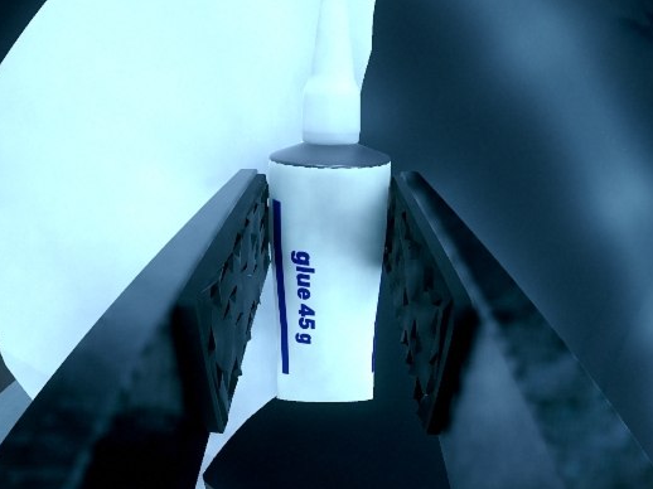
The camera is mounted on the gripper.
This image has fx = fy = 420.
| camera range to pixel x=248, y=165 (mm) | 122 |
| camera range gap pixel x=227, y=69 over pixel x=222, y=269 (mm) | 62 |
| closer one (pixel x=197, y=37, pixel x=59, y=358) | pixel x=197, y=37 |
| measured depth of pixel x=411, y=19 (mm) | 114 |
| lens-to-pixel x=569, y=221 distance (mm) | 128 |
